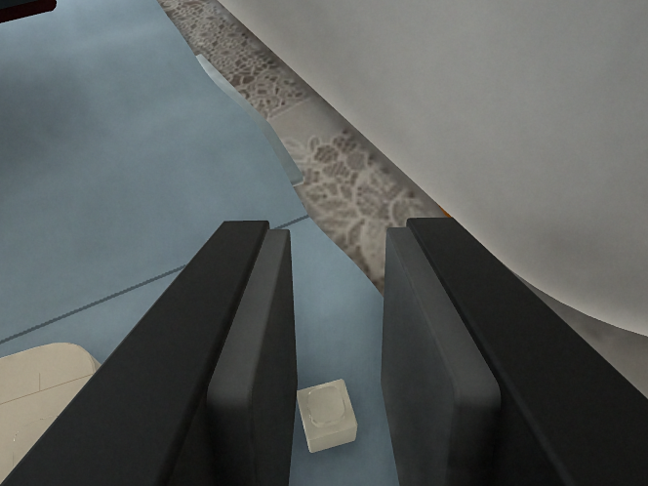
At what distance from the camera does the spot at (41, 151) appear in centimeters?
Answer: 11.9 centimeters.
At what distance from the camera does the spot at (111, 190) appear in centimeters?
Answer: 10.8 centimeters.
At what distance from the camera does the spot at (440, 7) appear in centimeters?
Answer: 6.8 centimeters.
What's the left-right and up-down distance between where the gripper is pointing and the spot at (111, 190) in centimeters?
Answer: Shift 5.3 centimeters left and 0.8 centimeters up.
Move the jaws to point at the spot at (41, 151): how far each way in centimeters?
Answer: Approximately 7.7 centimeters left and 1.5 centimeters up.
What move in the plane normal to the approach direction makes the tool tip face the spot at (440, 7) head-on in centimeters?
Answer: Slide 1.5 centimeters right and 4.2 centimeters up.
